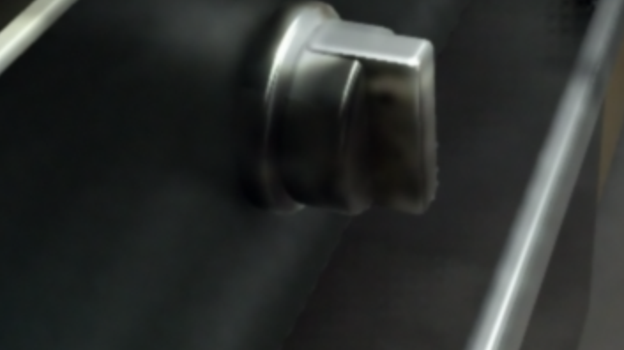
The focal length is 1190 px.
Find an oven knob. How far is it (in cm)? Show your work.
Position in the image: (334, 119)
Edge pixels: (239, 106), (434, 106)
Apparent size = 434 − 239 = 195 px
True size ≈ 3.8 cm
Distance = focal length × true size ÷ apparent size = 1190 × 3.8 ÷ 195 = 23.2 cm
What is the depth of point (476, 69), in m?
0.424
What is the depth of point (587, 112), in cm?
36.9
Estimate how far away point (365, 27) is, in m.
0.233
